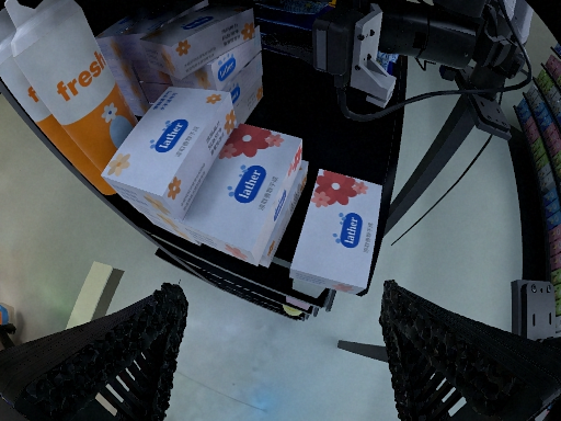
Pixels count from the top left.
the soap box at pixel (231, 190) ahead of fingertips along the approach axis:
3.6 inches
horizontal and vertical fingertip correction for the soap box at pixel (231, 190):
1.4 inches to the left, 0.6 inches up
pixel (451, 1) horizontal offset from tool tip:
5.2 inches to the right
